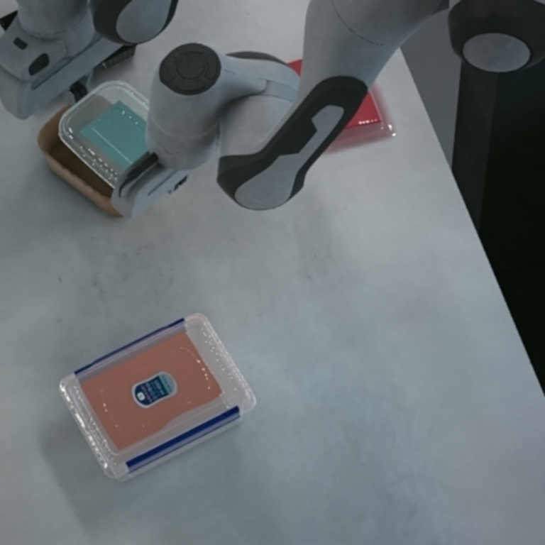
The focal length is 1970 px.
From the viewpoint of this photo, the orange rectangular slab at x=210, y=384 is 2.39m away.
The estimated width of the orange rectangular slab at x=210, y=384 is 0.20m.
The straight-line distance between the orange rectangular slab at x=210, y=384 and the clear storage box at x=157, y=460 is 0.12m.
